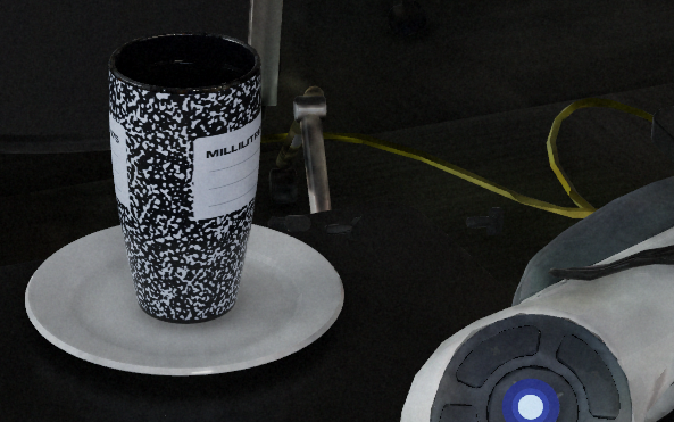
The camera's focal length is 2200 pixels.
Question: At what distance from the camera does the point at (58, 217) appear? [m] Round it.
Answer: Estimated at 3.0 m.

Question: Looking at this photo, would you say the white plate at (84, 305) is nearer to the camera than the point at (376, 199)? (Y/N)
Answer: Y

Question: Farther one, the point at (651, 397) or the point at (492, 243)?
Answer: The point at (492, 243) is further away.

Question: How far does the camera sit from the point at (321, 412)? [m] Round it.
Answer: I'd say 1.2 m.

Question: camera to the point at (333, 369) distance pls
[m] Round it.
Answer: Roughly 1.3 m from the viewpoint.

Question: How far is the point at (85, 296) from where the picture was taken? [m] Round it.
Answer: That's 1.3 m.

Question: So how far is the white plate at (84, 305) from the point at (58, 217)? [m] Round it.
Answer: Estimated: 1.7 m.

